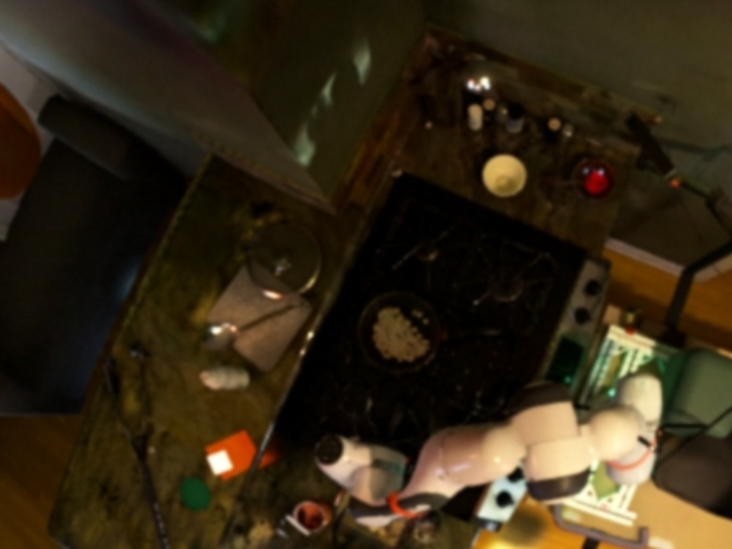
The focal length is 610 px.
straight-line distance the stove grate at column 426, row 291 to point column 360, row 262 = 0.2 metres
viewer distance to the stove grate at column 426, row 291 = 1.6 metres
Euclidean point column 320, row 193–point column 536, row 543 = 1.7 metres
